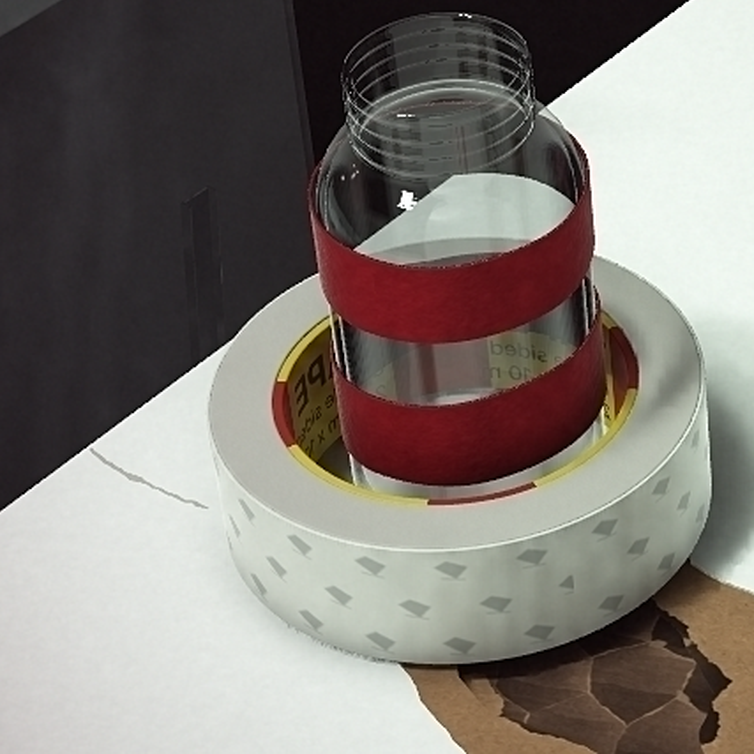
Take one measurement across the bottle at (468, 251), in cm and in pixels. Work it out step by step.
Actual size ~ 6.1 cm
Endpoints: (319, 273), (594, 234)
Size in pixels = sqrt((594 - 319)**2 + (273 - 234)**2) = 278 px
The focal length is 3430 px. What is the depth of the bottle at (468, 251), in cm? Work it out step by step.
Depth = focal length * actual size / size in pixels = 3430 * 6.1 / 278 = 75.3 cm
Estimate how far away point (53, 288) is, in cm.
128.0
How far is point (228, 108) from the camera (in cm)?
132.1
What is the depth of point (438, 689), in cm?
75.7
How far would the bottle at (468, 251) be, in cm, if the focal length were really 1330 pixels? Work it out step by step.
Depth = focal length * actual size / size in pixels = 1330 * 6.1 / 278 = 29.2 cm
